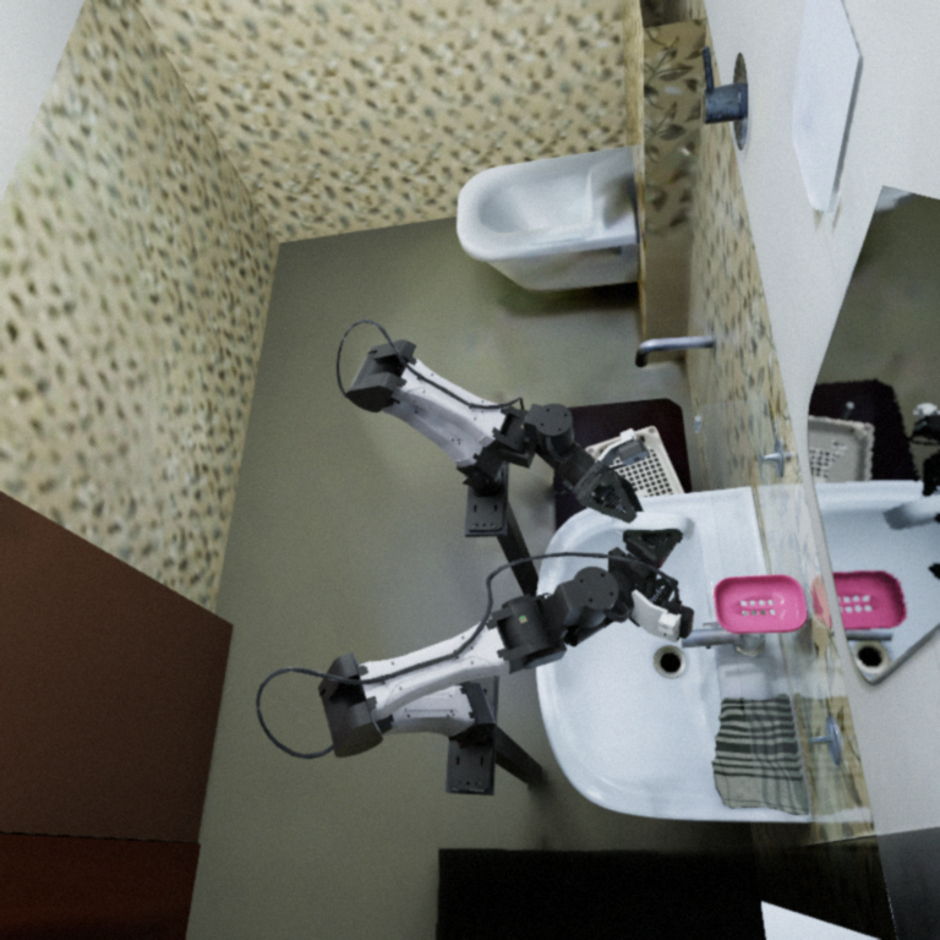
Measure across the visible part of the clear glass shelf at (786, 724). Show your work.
Physical span ≈ 10.1 cm
Edges: (749, 730), (831, 717)
Apparent span = √((831 − 749)² + (730 − 717)²) = 83 px
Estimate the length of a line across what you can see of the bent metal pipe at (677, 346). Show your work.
Physical span ≈ 18.2 cm
Edges: (635, 355), (714, 339)
Apparent span = √((714 − 635)² + (355 − 339)²) = 81 px
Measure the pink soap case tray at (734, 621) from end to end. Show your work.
Physical span ≈ 11.7 cm
Edges: (715, 606), (805, 602)
Apparent span = √((805 − 715)² + (606 − 602)²) = 90 px
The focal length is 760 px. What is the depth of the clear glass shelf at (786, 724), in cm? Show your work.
Depth = focal length × physical span / apparent span = 760 × 10.1 / 83 = 92.5 cm
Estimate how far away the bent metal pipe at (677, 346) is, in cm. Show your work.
Depth = focal length × physical span / apparent span = 760 × 18.2 / 81 = 170.8 cm
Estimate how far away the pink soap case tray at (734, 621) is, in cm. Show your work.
Depth = focal length × physical span / apparent span = 760 × 11.7 / 90 = 98.8 cm
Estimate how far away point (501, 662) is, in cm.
93.5
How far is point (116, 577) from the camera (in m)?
1.839
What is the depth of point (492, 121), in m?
2.590
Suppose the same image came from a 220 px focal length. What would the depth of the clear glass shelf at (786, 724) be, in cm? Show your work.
Depth = focal length × physical span / apparent span = 220 × 10.1 / 83 = 26.8 cm
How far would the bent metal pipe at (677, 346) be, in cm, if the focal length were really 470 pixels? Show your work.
Depth = focal length × physical span / apparent span = 470 × 18.2 / 81 = 105.6 cm
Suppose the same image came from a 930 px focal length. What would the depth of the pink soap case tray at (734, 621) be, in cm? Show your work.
Depth = focal length × physical span / apparent span = 930 × 11.7 / 90 = 120.9 cm
